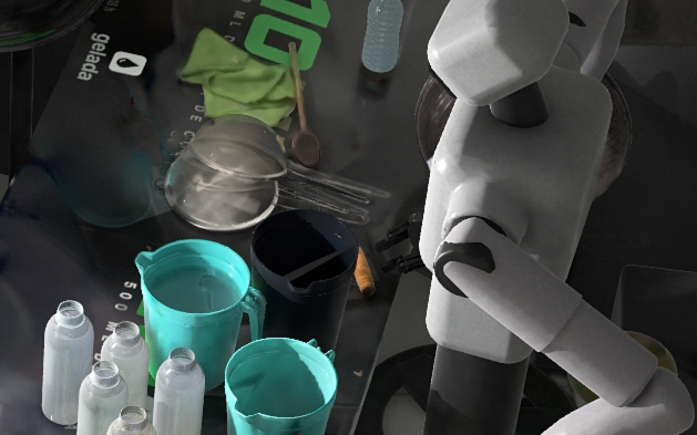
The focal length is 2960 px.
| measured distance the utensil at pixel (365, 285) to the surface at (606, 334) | 0.8 meters |
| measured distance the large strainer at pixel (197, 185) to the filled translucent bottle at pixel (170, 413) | 0.6 meters |
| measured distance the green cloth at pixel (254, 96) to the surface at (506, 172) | 1.0 meters |
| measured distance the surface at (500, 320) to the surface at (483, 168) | 0.2 meters |
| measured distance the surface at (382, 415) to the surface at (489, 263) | 1.5 meters |
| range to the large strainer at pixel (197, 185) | 4.5 meters |
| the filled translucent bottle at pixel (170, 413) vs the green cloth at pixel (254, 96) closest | the filled translucent bottle |
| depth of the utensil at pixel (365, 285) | 4.4 meters |
